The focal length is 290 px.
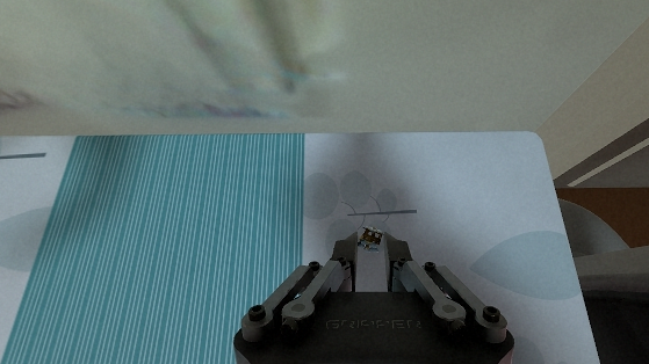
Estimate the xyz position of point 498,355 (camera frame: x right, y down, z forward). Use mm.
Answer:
(54, 53, 79)

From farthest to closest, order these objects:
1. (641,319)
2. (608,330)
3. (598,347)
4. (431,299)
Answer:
1. (598,347)
2. (608,330)
3. (641,319)
4. (431,299)

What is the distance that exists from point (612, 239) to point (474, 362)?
0.871 meters

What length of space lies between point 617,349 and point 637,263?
0.134m

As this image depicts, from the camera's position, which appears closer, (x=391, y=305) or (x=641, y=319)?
(x=391, y=305)

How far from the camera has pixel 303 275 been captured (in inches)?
4.88

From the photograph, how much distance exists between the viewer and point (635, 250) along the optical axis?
0.355 metres

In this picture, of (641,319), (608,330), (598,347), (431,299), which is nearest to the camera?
(431,299)

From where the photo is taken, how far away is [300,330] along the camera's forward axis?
97mm

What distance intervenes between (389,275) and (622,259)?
444mm

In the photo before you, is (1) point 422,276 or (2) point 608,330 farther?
(2) point 608,330

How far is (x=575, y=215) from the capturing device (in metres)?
0.651

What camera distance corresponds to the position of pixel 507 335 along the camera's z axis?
86 mm

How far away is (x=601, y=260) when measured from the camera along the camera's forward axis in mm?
396

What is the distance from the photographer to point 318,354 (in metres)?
0.088

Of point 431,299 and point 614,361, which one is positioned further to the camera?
point 614,361

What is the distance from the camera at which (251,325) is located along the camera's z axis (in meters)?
0.095

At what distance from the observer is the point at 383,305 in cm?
10.8

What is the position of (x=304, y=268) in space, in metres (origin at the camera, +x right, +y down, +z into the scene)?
(-0.006, 0.038, 0.128)

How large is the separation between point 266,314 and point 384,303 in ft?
0.143

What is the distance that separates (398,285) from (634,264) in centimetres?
38.9

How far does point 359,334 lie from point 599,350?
0.532m

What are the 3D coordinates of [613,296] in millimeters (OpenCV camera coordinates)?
(373, 145, 310)
